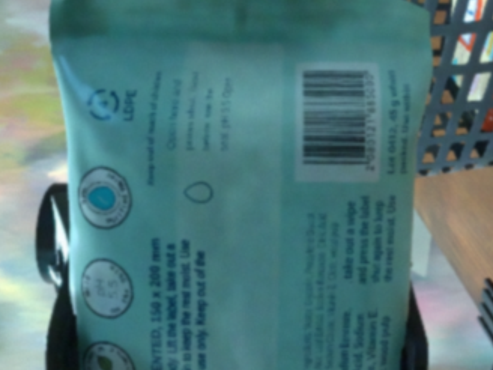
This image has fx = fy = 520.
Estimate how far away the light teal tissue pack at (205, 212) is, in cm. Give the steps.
Real size ≈ 7.2 cm
Opposite edges: (69, 212), (413, 212)
Size in the image = 413 - 69 = 344 px
Distance from the camera = focal length × real size / size in the image = 520 × 7.2 / 344 = 10.9 cm
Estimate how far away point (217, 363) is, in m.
0.11
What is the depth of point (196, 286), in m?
0.11
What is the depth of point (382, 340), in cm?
11.1
